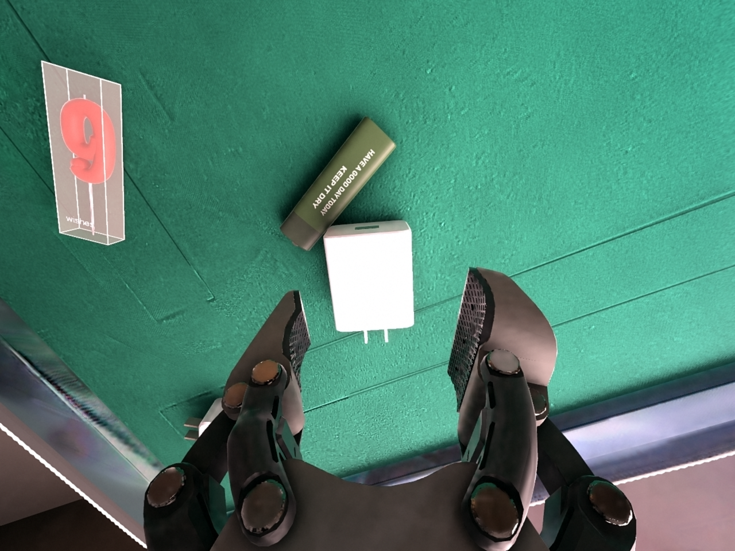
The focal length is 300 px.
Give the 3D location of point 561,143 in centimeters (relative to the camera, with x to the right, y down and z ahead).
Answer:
(10.9, -7.4, 16.6)

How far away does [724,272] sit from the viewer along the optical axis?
194 millimetres

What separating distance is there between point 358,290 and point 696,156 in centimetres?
20.8

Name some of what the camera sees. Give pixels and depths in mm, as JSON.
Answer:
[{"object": "clear box", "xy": [77, 97], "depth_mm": 149}, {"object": "large white charger", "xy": [370, 302], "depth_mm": 169}, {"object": "olive-green stick", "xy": [315, 206], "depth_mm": 169}]

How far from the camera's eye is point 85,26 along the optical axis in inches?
5.85

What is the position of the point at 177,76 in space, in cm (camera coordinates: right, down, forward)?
(-10.0, -10.5, 15.6)

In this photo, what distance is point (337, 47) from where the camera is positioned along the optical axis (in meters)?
0.15

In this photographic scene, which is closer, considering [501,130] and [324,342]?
[501,130]

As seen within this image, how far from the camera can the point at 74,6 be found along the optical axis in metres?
0.15

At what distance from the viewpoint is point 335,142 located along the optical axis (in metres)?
0.17

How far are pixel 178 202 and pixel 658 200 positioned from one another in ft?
0.95

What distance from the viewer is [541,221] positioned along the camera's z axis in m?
0.18

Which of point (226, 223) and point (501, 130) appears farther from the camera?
point (226, 223)

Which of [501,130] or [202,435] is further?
[501,130]

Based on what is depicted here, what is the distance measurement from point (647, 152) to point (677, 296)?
0.340ft

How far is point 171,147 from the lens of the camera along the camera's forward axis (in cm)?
16.9

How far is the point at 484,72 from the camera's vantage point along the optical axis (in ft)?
0.51

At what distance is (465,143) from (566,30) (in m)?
0.07
